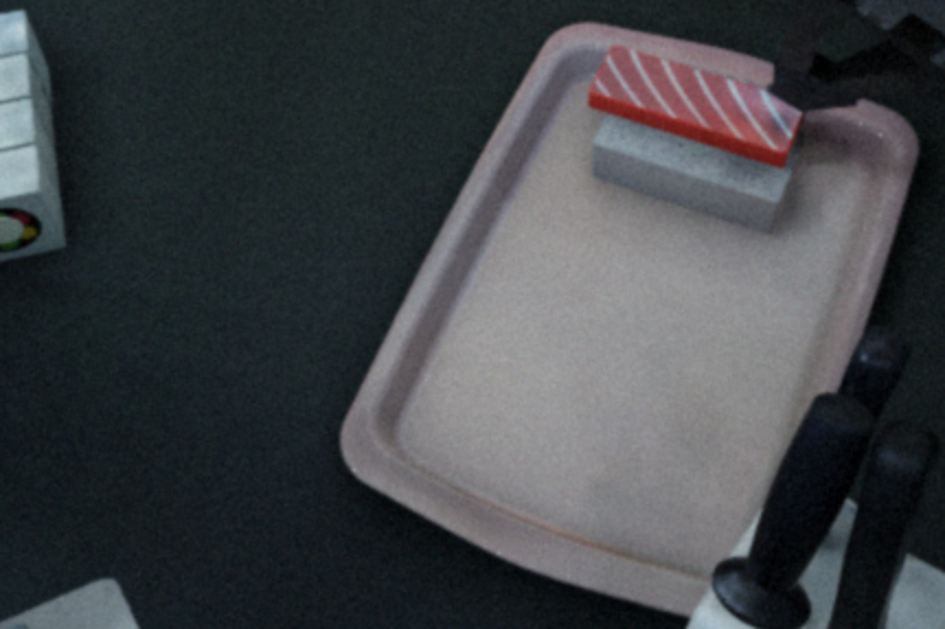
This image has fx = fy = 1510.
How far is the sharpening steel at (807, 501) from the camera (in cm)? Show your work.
Real size ≈ 5.7 cm
Edges: (746, 624), (858, 401)
Apparent size = √((858 - 746)² + (624 - 401)²) = 250 px
Depth = focal length × real size / apparent size = 1510 × 5.7 / 250 = 34.4 cm
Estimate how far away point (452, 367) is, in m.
0.533
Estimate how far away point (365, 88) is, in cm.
61.1
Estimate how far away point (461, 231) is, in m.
0.550
